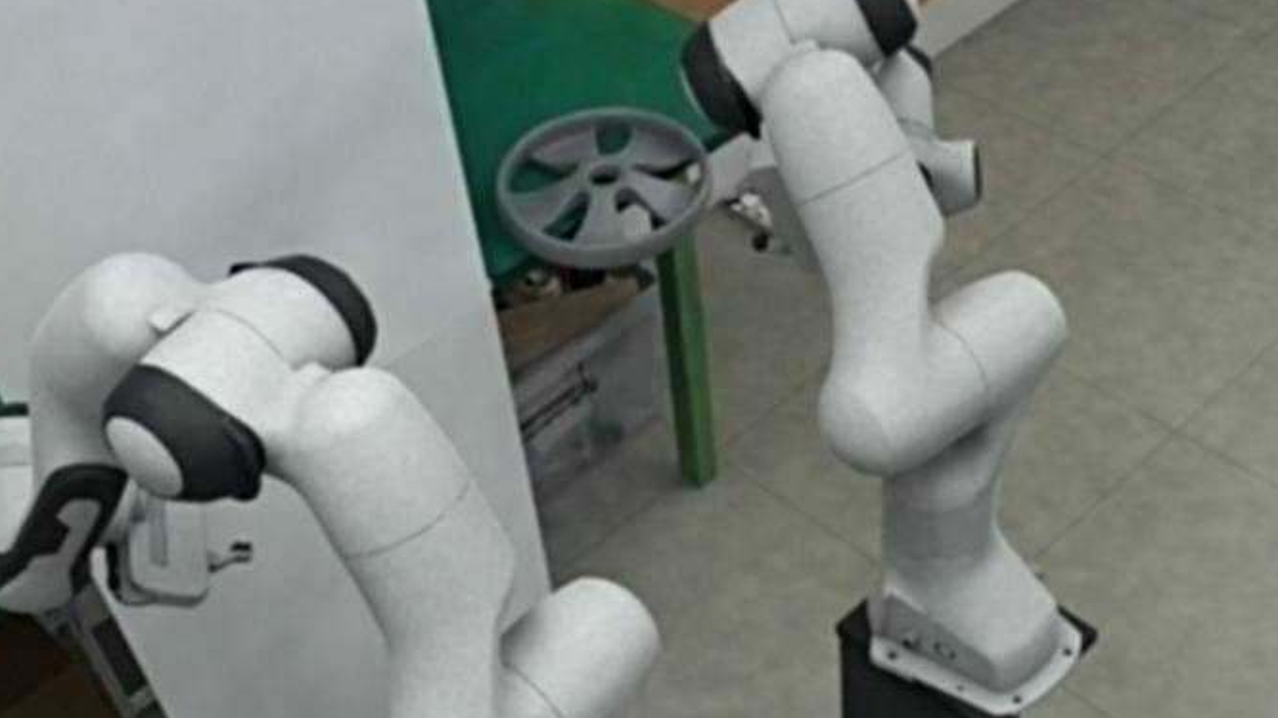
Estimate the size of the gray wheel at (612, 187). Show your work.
True span ≈ 29.3 cm
Edge pixels: (494, 187), (712, 187)
Span in pixels = 712 − 494 = 218 px
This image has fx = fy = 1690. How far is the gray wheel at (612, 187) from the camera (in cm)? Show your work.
Depth = focal length × true span ÷ span in pixels = 1690 × 29.3 ÷ 218 = 227.1 cm
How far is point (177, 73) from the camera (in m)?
1.723
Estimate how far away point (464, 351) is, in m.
2.238
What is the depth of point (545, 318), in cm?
281.9
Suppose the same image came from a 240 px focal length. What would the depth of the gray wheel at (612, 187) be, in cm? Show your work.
Depth = focal length × true span ÷ span in pixels = 240 × 29.3 ÷ 218 = 32.3 cm
